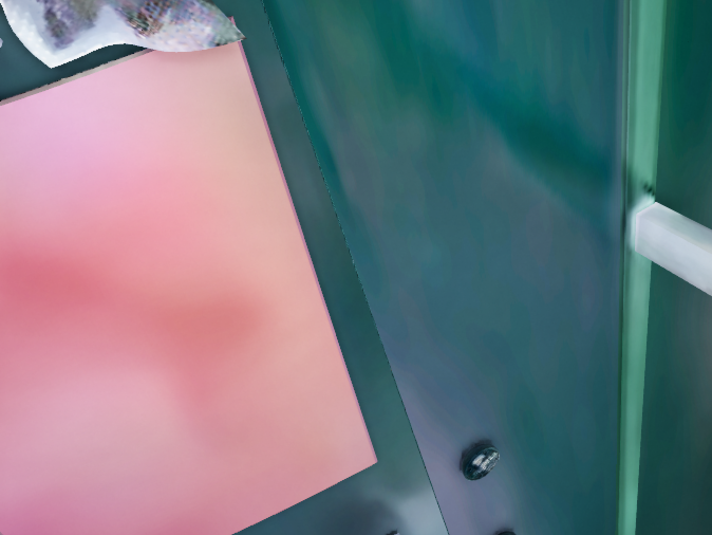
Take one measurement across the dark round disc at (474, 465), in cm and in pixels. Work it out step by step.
Physical span ≈ 6.9 cm
Edges: (464, 476), (494, 446)
Span in the image = √((494 - 464)² + (476 - 446)²) = 42 px
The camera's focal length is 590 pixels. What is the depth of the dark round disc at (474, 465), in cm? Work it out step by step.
Depth = focal length × physical span / span in the image = 590 × 6.9 / 42 = 96.9 cm
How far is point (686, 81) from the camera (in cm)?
78.4
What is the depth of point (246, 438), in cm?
70.2
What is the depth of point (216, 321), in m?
0.604
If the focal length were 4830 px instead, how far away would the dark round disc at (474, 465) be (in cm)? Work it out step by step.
Depth = focal length × physical span / span in the image = 4830 × 6.9 / 42 = 793.5 cm
